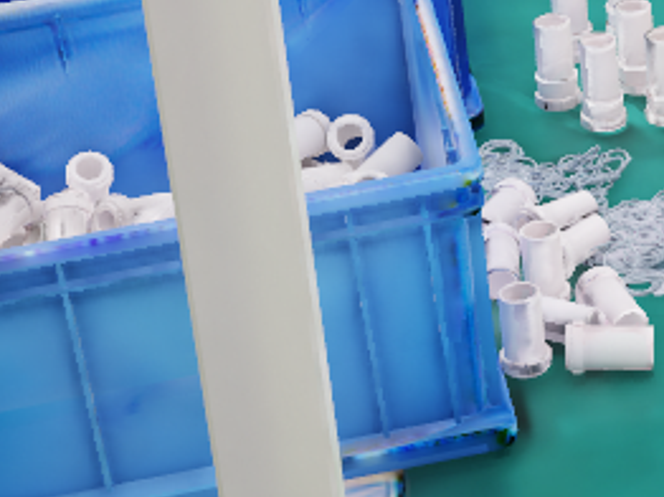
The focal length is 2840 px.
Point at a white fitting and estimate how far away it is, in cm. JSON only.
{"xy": [528, 358], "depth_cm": 163.7}
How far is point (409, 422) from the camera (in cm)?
157.4
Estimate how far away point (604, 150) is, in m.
1.901
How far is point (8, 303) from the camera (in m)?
1.494
